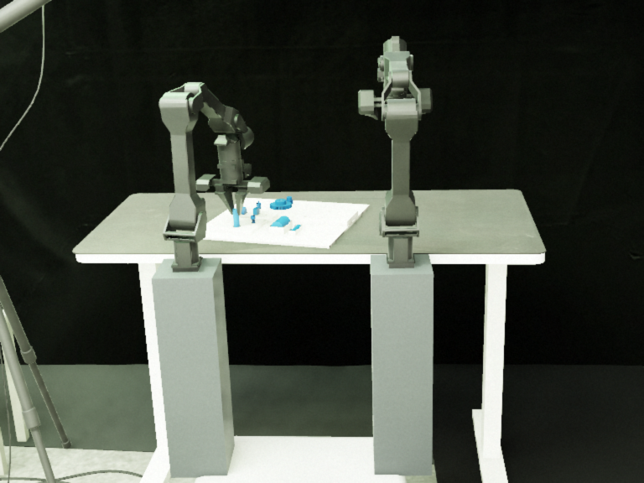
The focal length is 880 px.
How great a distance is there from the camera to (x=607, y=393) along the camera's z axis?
293.7cm

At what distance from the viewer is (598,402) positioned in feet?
9.47

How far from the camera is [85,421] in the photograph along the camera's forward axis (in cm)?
288.0

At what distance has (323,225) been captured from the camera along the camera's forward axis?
2.32 metres

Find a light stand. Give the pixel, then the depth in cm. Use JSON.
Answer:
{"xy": [28, 412], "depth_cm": 210.0}

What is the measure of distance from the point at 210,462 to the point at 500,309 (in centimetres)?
87.6

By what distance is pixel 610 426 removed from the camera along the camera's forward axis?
2.74 m

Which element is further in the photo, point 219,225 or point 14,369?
point 219,225

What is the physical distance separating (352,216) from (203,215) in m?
0.48

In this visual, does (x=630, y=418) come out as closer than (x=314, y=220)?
No

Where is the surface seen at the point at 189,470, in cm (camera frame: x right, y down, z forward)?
(-32.6, 56.0, 215.3)

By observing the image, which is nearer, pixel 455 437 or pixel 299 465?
pixel 299 465

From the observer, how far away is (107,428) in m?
2.83

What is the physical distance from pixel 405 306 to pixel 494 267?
1.517 feet

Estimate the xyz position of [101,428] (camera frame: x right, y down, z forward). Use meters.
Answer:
(-0.709, 0.604, 2.830)

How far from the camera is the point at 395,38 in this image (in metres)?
2.13

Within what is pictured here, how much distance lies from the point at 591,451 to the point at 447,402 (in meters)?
0.50

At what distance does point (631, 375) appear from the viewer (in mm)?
3058
